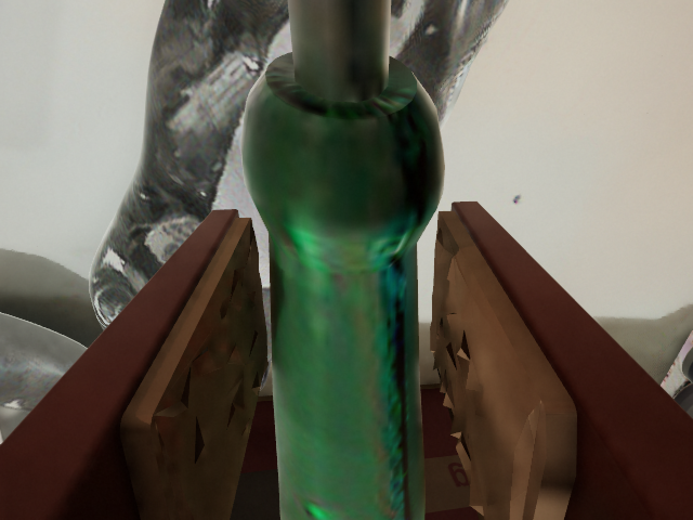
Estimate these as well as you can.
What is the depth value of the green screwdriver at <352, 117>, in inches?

1.6

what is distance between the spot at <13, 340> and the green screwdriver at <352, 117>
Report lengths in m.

0.294

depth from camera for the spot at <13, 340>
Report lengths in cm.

26.7

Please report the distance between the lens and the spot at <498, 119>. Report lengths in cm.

30.8

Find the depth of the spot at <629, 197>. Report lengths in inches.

14.5

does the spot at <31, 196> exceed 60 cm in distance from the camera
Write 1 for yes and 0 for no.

0

